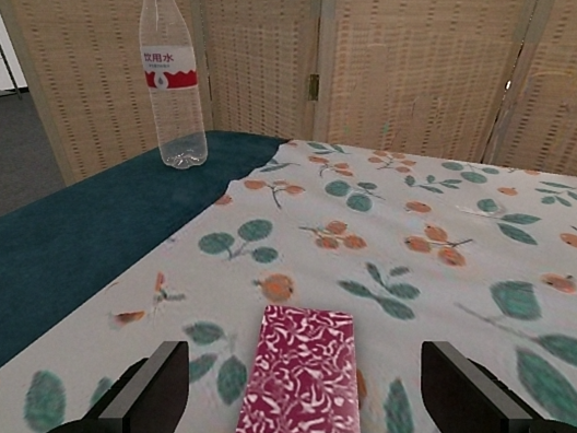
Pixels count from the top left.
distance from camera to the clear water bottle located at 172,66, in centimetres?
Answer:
The clear water bottle located at 172,66 sits 34.4 centimetres from the camera.
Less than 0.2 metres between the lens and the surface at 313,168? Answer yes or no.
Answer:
no
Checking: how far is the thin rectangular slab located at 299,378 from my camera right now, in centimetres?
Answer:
The camera is separated from the thin rectangular slab located at 299,378 by 16.8 centimetres.
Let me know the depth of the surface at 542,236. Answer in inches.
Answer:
From the lens, the surface at 542,236 is about 11.5 inches away.
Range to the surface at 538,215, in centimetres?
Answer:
The surface at 538,215 appears at a camera distance of 32.3 centimetres.
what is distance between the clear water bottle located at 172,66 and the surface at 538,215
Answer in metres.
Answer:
The estimated distance from the surface at 538,215 to the clear water bottle located at 172,66 is 0.428 metres.
